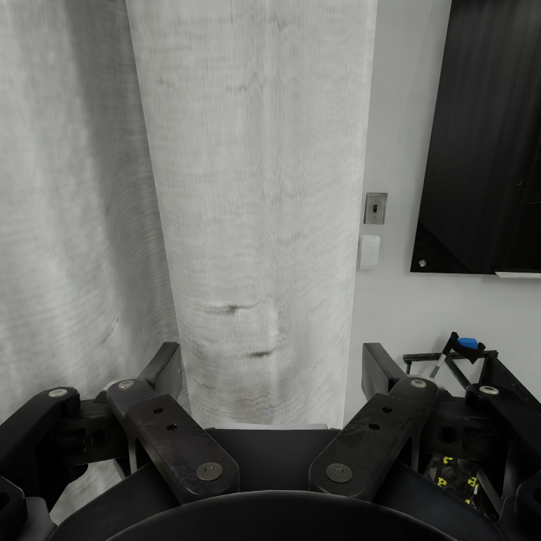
Estimate the camera's range to the surface at (x=351, y=358). (Unit: centimetres)
Answer:
162.5 cm
depth from camera for the surface at (x=365, y=525)
(Unit: centimetres)
Answer:
4.2 cm
Is the surface at (x=505, y=303) nearer than 70 cm to the camera or not? Reply YES or NO.
Answer:
NO
So how far away from us is the surface at (x=276, y=115) in this picture, in centimetres?
Answer:
13.6 cm
So how far away from us is the surface at (x=167, y=463) in this picture, in centimetres?
Answer:
8.0 cm
depth of the surface at (x=25, y=391)
(Unit: centimetres)
Answer:
13.5 cm
Guess how far the surface at (x=198, y=182) is from the lens. (Unit: centimetres)
Answer:
14.0 cm
need distance the surface at (x=351, y=358) to the surface at (x=505, y=303)
(Unit: centimetres)
Answer:
61.5 cm
